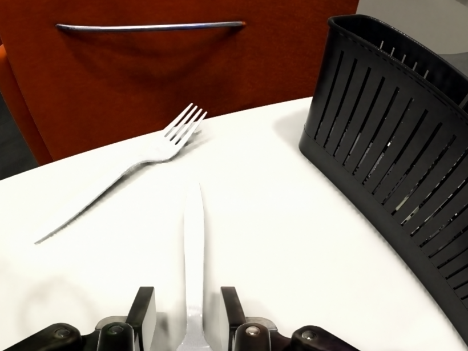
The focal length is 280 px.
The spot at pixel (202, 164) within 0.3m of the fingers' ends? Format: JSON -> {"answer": true}
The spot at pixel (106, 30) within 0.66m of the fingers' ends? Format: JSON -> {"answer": true}
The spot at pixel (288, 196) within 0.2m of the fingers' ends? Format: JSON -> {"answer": true}
